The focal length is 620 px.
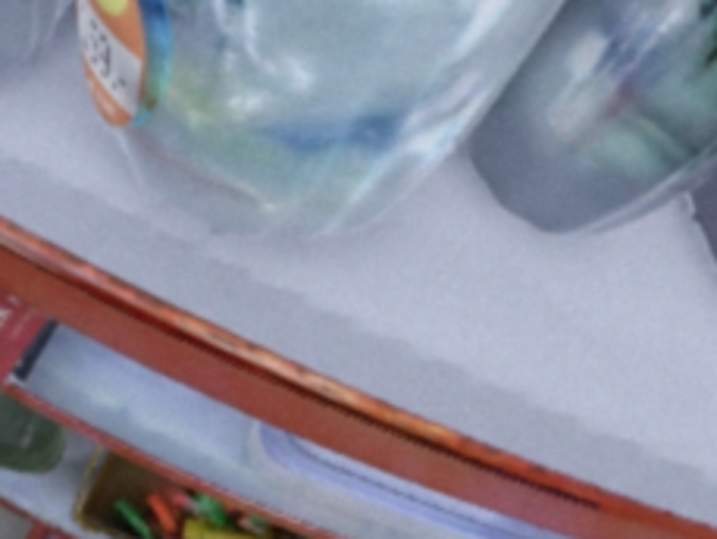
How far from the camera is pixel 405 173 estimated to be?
0.142 metres

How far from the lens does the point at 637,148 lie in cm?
15.3

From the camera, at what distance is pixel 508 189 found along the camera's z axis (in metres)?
0.191

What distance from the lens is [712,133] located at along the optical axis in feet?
0.454

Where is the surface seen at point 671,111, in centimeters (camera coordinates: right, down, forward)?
(7.9, -3.8, 13.8)

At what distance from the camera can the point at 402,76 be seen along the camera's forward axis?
10.1 centimetres

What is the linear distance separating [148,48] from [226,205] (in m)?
0.047

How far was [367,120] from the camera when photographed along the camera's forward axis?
4.43 inches

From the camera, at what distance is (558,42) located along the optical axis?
14.9 centimetres

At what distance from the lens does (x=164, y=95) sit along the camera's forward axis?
0.114 meters

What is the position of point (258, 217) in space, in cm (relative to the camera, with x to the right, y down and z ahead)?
(-2.4, -1.2, 14.4)

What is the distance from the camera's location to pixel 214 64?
101 mm

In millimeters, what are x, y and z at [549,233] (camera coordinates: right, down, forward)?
(65, -12, 204)
